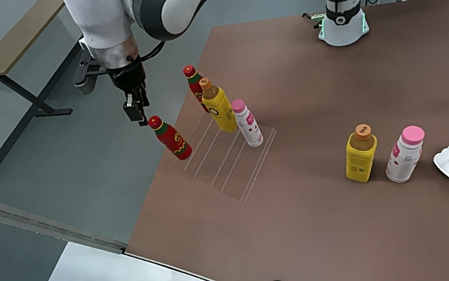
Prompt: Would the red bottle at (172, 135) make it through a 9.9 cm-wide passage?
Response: yes

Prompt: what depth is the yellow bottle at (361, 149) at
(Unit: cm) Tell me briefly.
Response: It's about 60.5 cm away.

